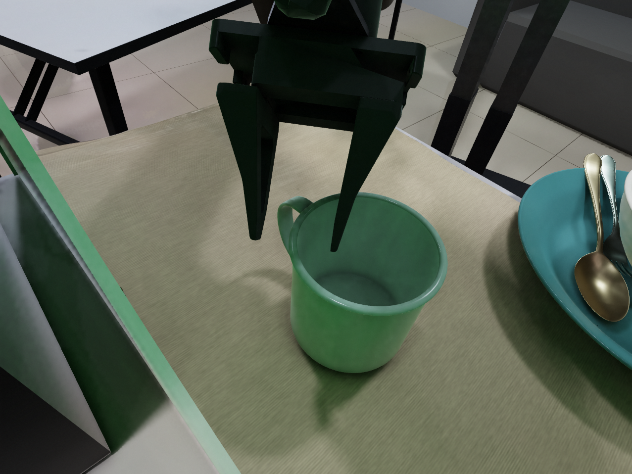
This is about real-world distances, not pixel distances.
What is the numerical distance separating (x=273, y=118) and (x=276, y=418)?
17.6 cm

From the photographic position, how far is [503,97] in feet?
2.648

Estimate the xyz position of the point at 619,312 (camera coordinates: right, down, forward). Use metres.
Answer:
(0.226, 0.056, 0.279)

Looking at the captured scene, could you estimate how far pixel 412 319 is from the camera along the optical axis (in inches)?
8.12

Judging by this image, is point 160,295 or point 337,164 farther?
point 337,164

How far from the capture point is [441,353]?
0.258 metres

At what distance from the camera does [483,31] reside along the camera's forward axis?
2.468 feet

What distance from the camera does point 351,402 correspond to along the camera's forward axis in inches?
9.09

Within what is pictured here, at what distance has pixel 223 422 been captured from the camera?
217mm

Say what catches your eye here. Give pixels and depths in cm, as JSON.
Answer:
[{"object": "green board", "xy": [13, 168], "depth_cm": 33.7}, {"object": "green mug", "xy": [362, 305], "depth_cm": 18.0}, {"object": "fork", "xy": [614, 251], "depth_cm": 32.5}]

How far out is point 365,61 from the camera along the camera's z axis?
182 millimetres

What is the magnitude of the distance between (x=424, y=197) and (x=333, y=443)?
24.1 cm

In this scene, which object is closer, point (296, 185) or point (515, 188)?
point (296, 185)

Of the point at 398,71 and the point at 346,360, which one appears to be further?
the point at 346,360

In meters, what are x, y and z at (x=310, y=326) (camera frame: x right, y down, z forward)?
(-0.003, 0.052, 0.218)

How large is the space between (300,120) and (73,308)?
0.202 m

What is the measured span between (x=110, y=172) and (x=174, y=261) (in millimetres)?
132

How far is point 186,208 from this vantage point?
331 millimetres
